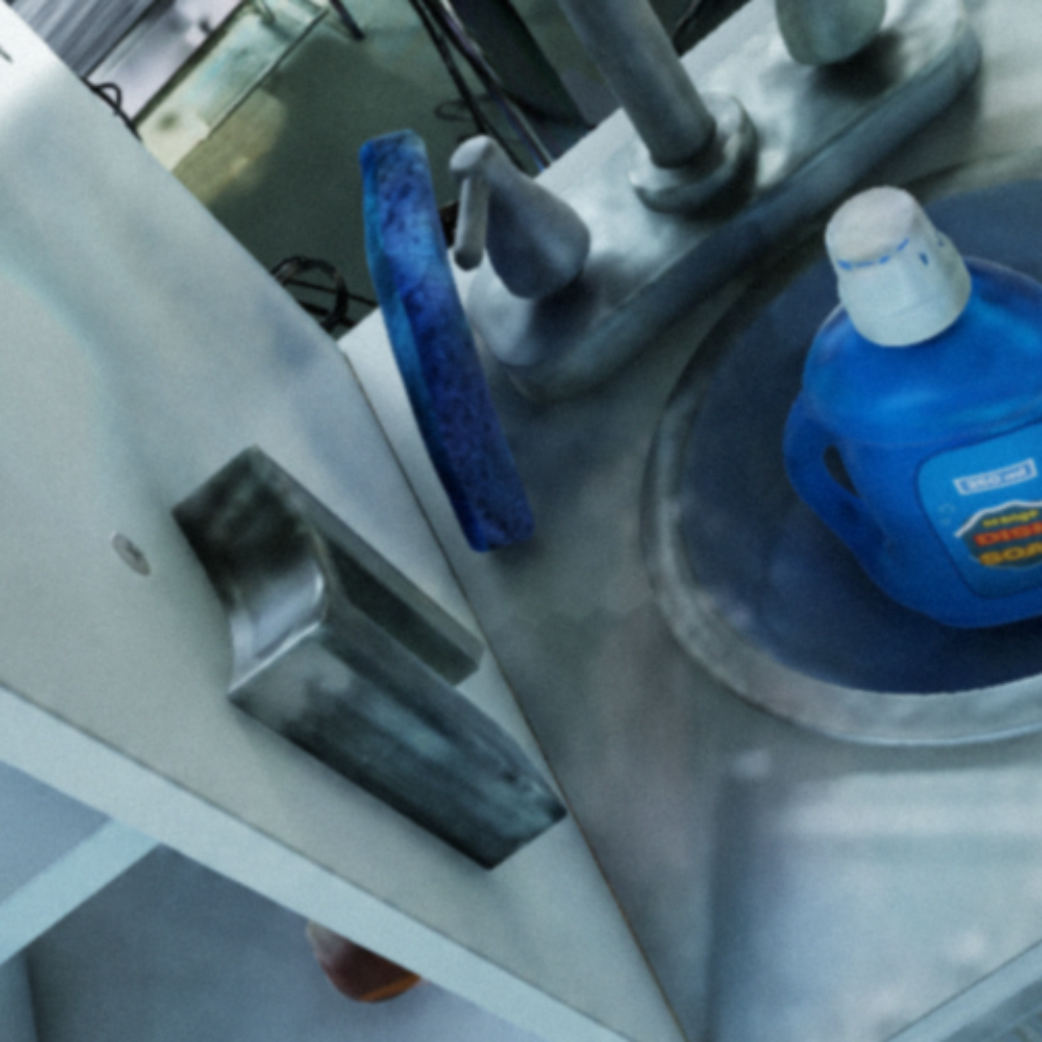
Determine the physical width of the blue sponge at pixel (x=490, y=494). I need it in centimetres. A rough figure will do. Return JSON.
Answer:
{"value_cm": 2}
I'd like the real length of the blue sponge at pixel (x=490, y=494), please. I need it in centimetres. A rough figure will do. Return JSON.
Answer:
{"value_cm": 12}
